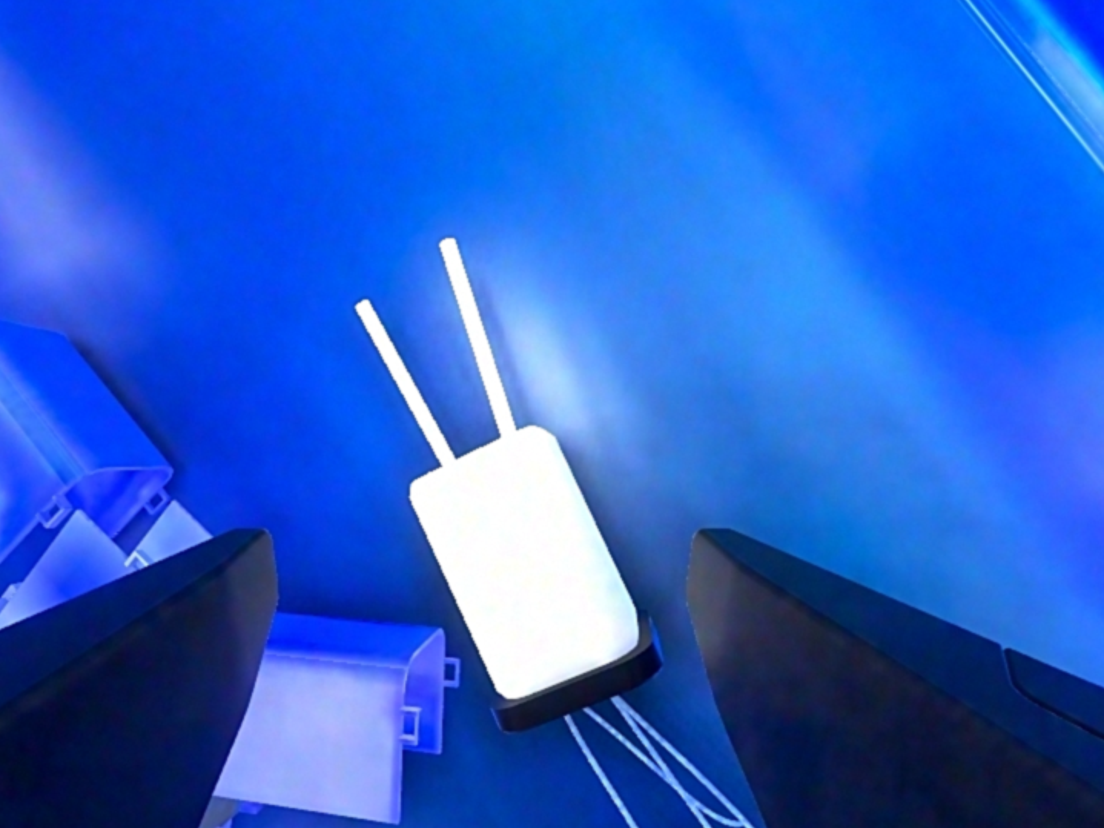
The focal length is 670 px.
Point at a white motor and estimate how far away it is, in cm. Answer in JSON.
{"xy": [522, 503], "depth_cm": 10.1}
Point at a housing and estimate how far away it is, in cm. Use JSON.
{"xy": [13, 387], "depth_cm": 11.9}
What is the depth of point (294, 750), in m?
0.109
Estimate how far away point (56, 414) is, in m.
0.121
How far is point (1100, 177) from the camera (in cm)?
10.8
